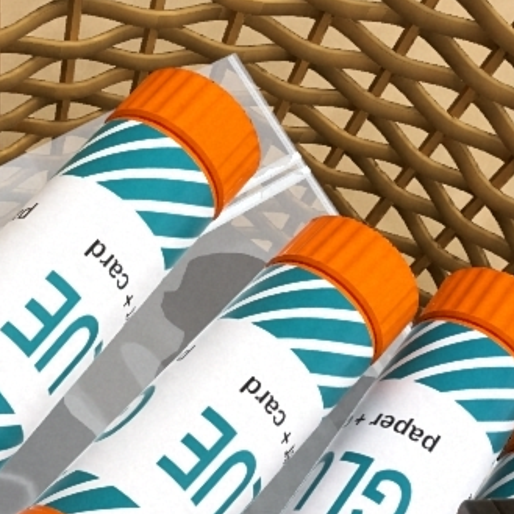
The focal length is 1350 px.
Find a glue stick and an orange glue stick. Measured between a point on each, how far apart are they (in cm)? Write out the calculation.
Glue stick: pixel (405, 489), depth ≈ 16.2 cm
Orange glue stick: pixel (180, 149), depth ≈ 16.5 cm
Offset in the image plane ≈ 4.9 cm
Depth offset = 16.5 - 16.2 = 0.3 cm
Straight-line distance = sqrt(offset in the image plane^2 + depth offset^2) = sqrt(4.9^2 + 0.3^2) = 4.9 cm
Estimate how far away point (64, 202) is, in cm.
15.9
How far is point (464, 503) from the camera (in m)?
0.086
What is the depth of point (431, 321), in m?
0.180
